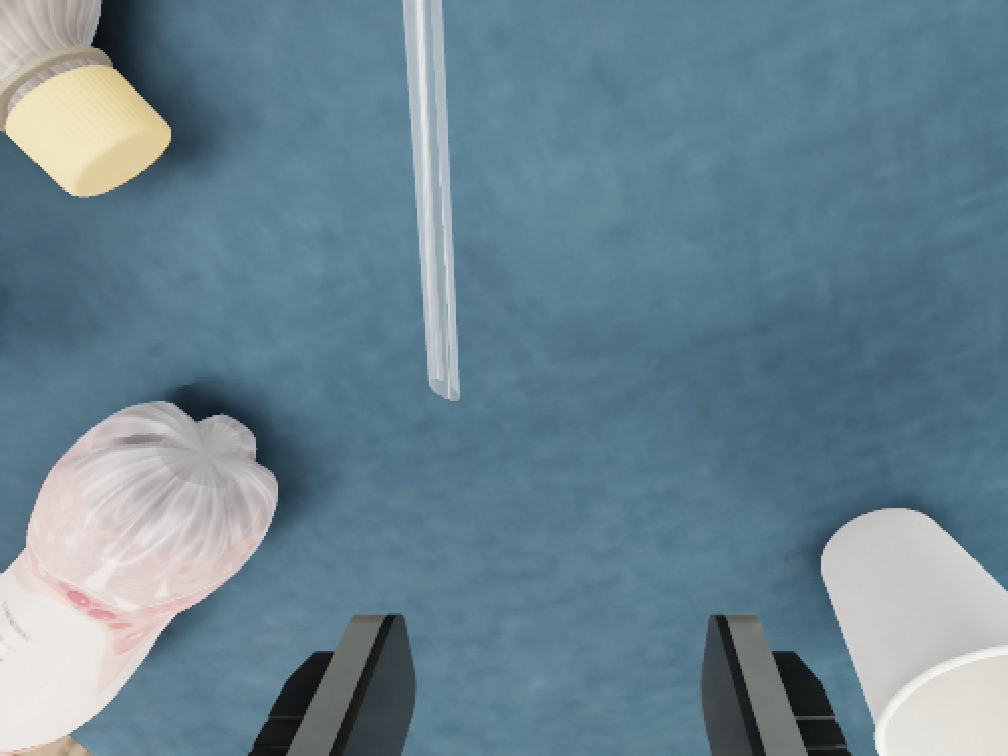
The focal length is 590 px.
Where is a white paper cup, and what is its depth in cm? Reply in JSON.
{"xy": [940, 706], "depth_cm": 23.7}
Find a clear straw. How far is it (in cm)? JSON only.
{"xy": [428, 105], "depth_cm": 17.6}
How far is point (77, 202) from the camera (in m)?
0.199
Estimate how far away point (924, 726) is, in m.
0.231
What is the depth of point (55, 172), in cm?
15.1
